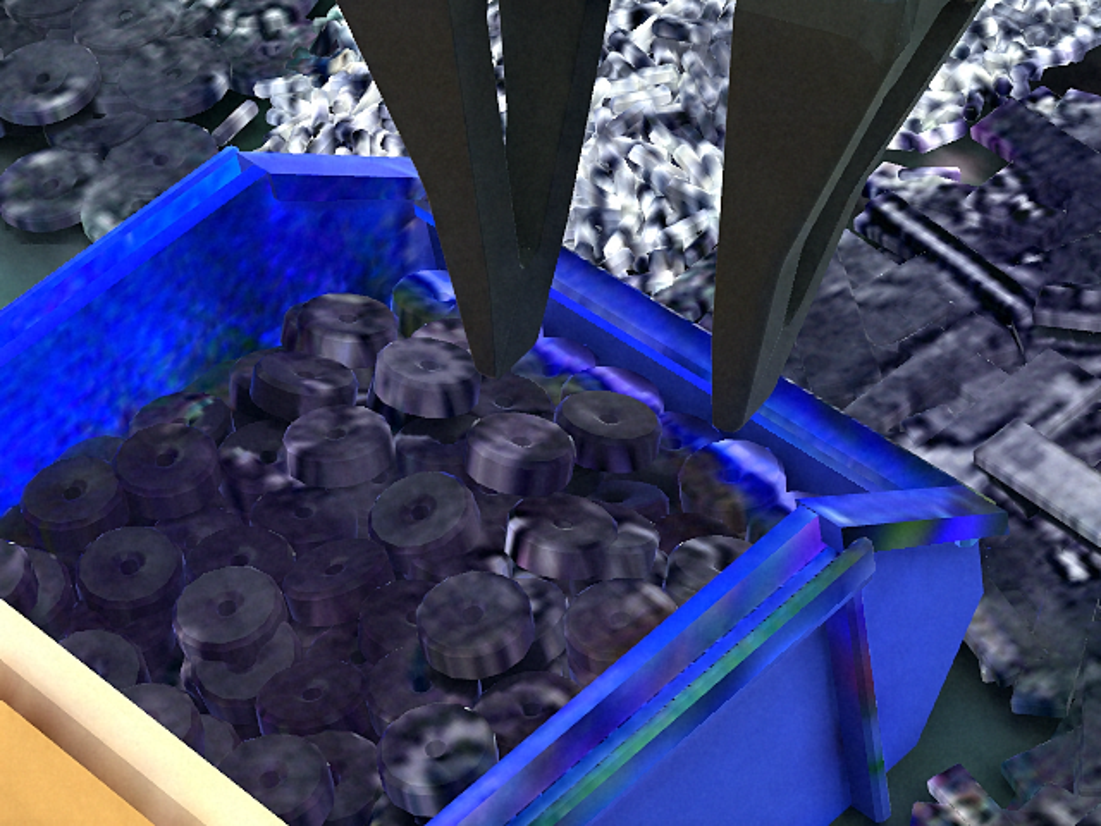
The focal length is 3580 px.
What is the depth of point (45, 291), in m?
0.510
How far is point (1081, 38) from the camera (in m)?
0.595
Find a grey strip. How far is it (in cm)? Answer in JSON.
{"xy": [1074, 480], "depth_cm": 52.0}
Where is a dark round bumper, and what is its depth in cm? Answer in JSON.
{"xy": [504, 449], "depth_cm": 48.4}
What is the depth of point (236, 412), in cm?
51.9
